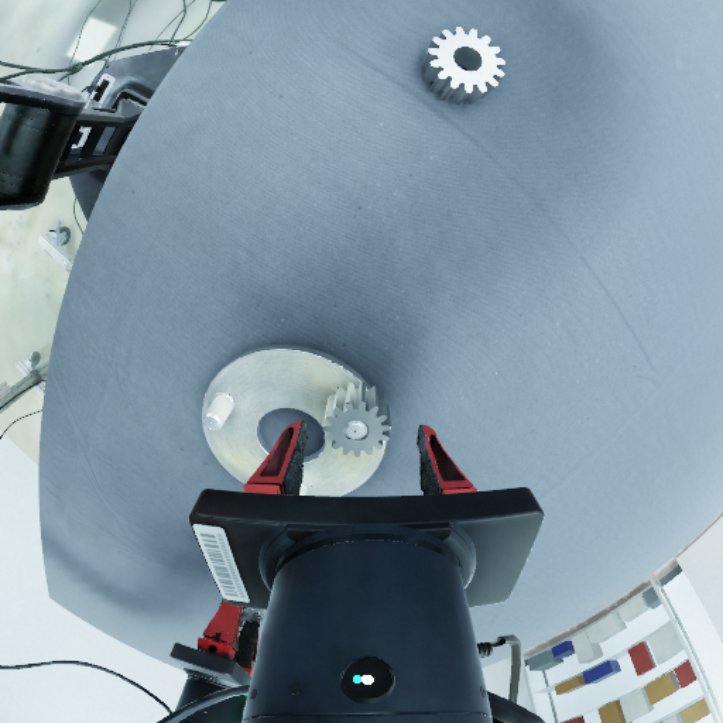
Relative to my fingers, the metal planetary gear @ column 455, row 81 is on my right.
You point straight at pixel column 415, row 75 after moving three centimetres to the right and twenty centimetres up.
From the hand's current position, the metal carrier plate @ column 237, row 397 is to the left.
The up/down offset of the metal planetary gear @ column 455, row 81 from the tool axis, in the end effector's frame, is eighteen centimetres up.
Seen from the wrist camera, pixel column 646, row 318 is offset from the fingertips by twenty-two centimetres to the right.
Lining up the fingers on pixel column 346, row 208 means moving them one centimetre to the left and eleven centimetres up.
